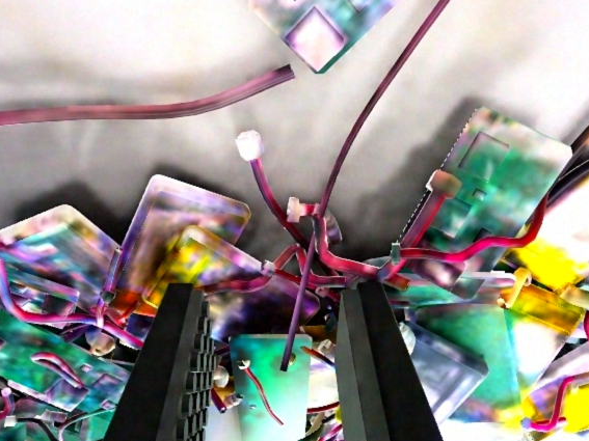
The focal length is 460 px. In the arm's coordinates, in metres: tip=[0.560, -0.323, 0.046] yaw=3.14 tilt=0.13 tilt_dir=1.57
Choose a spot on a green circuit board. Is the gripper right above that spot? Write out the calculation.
Green circuit board: at (292, 403)
Where the gripper would land: (275, 295)
Offset right in the picture ≈ 0.004 m
Offset up in the picture ≈ -0.032 m
Picture right, in the arm's axes = (cos(yaw), sin(yaw)) = (cos(3.14), sin(3.14)) = (-1.000, 0.002)
Picture up, in the arm's axes = (-sin(yaw), cos(yaw)) = (-0.002, -1.000)
Move = offset right × picture right + offset up × picture up = 0.004 × (-1.000, 0.002) + (-0.032) × (-0.002, -1.000) = (-0.004, 0.032) m
Target = tip + move = (0.560, -0.323) + (-0.004, 0.032) = (0.556, -0.291) m
Length of the move = √((-0.004)² + 0.032²) = 0.032 m
Lined up (within 0.02 m)? 0.032 ≥ 0.02, so no
